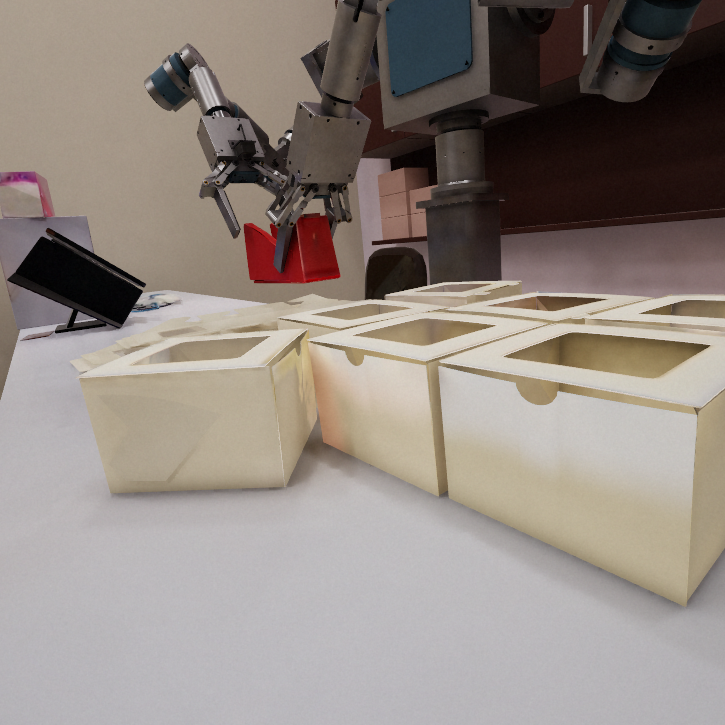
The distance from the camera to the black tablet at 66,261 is 1199 mm.
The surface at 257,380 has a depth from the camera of 310 mm.
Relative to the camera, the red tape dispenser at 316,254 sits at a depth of 657 mm.
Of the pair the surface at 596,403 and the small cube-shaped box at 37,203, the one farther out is the small cube-shaped box at 37,203.
